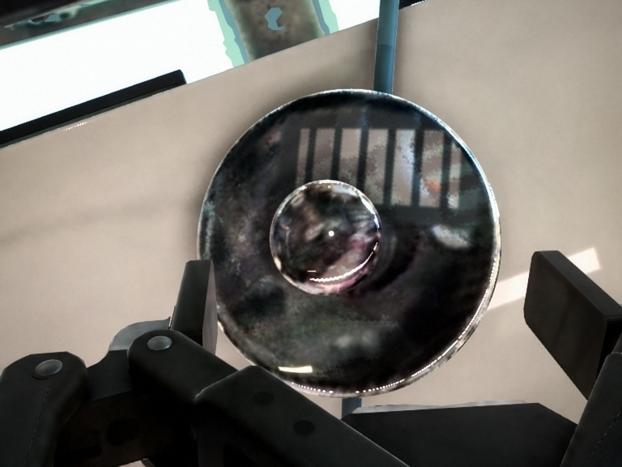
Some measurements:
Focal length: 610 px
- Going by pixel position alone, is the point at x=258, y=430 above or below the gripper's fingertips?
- below
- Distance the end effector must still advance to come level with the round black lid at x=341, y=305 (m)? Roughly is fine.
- approx. 0.06 m
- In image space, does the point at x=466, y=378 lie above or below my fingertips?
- below
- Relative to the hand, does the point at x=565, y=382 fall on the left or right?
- right
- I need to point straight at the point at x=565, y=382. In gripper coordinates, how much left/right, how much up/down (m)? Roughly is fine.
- right by 0.12 m; down by 0.11 m
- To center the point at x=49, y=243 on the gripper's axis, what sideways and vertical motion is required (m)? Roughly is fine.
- left by 0.13 m; down by 0.04 m
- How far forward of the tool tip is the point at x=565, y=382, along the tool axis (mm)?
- approx. 91 mm
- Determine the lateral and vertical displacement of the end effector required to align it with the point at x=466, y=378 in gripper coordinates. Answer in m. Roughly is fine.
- right by 0.07 m; down by 0.11 m
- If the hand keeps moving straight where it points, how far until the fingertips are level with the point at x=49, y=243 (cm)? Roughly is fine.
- approx. 11 cm
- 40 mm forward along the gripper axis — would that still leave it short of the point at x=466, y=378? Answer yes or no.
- yes
